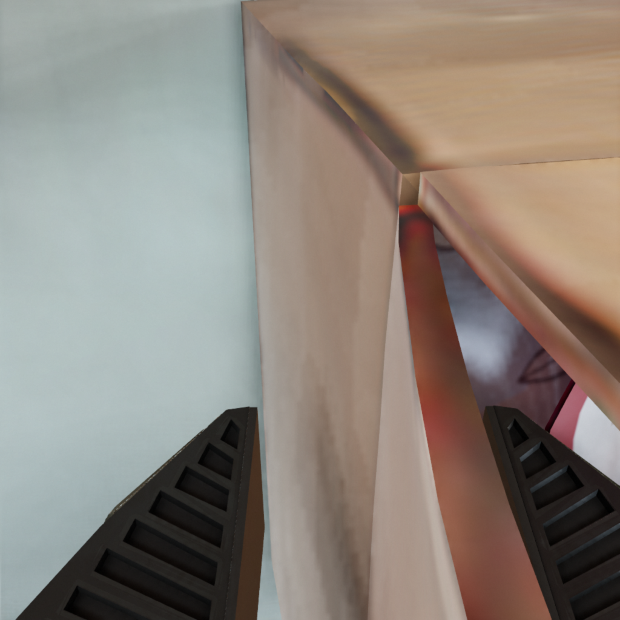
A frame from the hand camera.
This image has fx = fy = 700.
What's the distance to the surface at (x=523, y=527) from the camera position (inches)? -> approximately 3.3in
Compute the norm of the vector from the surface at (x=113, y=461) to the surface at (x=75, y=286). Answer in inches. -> approximately 2.8in
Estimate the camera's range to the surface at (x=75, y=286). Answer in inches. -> approximately 8.5in
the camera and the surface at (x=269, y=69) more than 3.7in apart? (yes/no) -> yes
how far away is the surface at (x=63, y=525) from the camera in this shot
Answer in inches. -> approximately 10.3in
